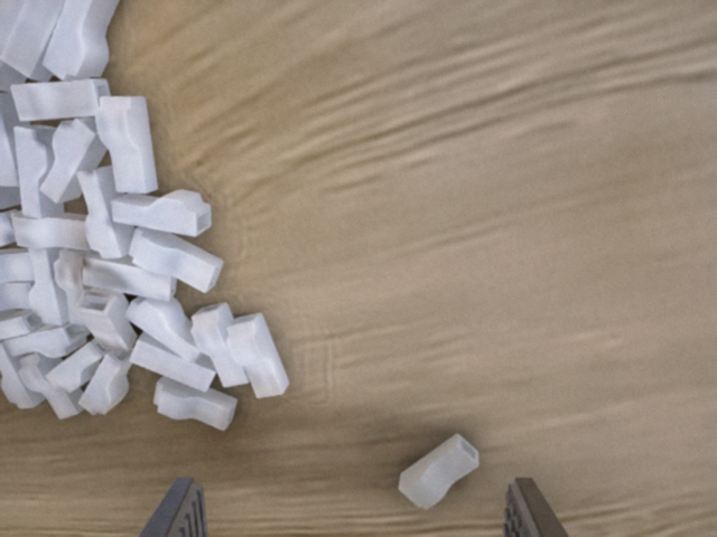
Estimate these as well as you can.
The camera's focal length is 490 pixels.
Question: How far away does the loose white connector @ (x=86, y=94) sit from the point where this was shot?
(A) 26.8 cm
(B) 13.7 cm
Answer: B

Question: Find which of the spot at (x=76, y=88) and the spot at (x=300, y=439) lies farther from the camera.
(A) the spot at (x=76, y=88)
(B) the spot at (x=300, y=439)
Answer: B

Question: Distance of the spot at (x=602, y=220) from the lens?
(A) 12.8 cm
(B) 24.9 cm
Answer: A

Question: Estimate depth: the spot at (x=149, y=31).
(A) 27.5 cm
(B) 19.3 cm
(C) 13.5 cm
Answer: C

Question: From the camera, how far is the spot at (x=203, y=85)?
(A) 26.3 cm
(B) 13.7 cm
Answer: B

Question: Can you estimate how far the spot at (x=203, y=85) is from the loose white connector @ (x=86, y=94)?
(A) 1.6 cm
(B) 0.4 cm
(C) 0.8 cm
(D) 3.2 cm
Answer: D

